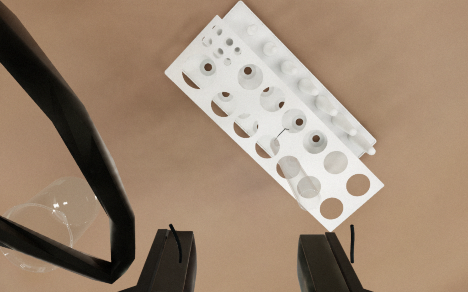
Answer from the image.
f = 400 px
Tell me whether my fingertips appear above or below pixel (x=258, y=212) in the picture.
below
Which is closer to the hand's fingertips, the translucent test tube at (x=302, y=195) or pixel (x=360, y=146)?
the translucent test tube at (x=302, y=195)
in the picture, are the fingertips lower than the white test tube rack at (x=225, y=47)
yes
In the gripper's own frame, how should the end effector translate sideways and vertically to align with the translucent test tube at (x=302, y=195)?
right by 5.2 centimetres / down by 3.7 centimetres
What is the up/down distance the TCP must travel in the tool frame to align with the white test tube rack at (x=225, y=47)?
up by 8.1 centimetres
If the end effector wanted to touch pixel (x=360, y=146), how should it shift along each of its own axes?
right by 12.9 centimetres / down by 2.3 centimetres / forward by 25.2 centimetres
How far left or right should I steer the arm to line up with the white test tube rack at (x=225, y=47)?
left by 1.3 centimetres
